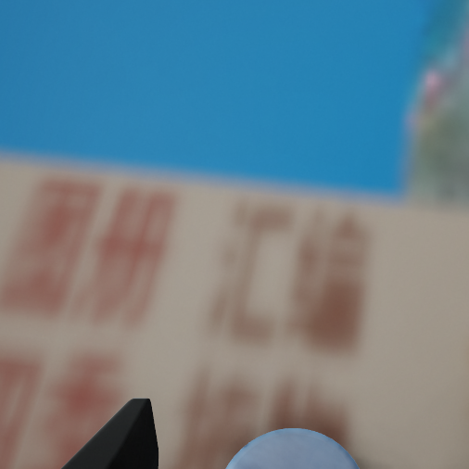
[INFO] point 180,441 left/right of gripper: Left
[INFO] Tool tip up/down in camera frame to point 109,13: Up
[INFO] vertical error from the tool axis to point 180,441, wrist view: Down 3.9 cm
